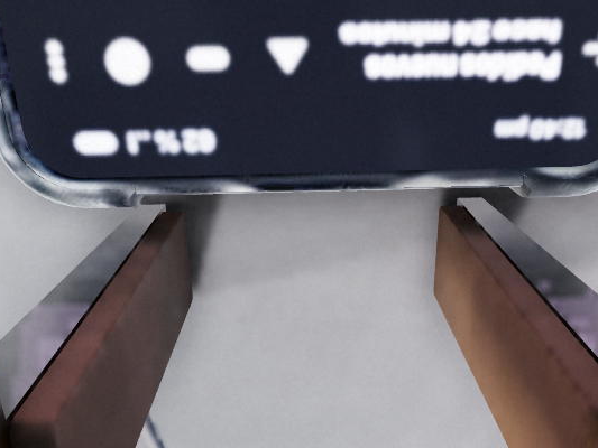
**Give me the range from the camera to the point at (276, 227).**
3.3 in

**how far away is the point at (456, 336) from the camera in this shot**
2.9 in

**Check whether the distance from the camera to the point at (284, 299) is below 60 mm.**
no

